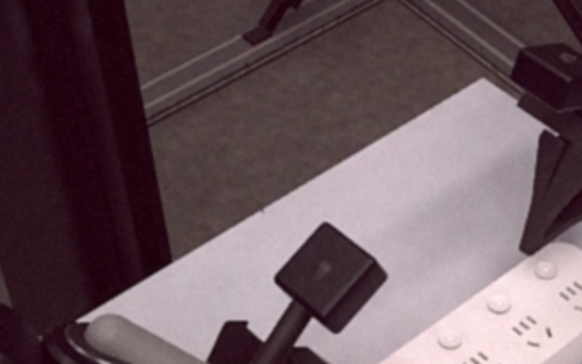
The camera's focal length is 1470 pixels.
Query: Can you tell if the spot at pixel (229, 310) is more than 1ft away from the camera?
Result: Yep
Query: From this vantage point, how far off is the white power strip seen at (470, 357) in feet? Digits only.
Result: 2.9
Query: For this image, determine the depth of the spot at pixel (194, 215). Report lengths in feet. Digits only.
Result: 6.4
